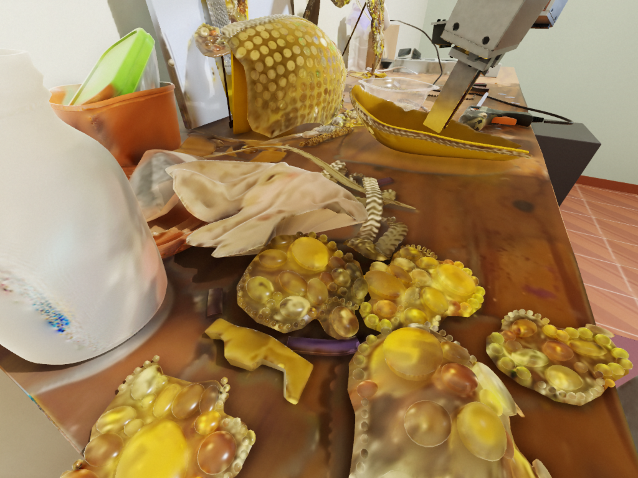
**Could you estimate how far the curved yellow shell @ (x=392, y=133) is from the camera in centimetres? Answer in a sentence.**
The curved yellow shell @ (x=392, y=133) lies at roughly 30.6 centimetres from the camera.

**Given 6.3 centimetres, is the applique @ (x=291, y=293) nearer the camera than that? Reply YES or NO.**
NO

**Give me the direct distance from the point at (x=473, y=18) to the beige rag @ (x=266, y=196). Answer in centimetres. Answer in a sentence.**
The actual distance between the point at (x=473, y=18) and the beige rag @ (x=266, y=196) is close to 21.2 centimetres.

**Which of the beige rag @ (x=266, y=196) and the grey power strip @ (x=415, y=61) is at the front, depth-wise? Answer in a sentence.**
In the comparison between the beige rag @ (x=266, y=196) and the grey power strip @ (x=415, y=61), the closer to the camera is the beige rag.

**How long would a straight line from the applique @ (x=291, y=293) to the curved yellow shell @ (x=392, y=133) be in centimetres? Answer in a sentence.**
The applique @ (x=291, y=293) and the curved yellow shell @ (x=392, y=133) are 23.4 centimetres apart.

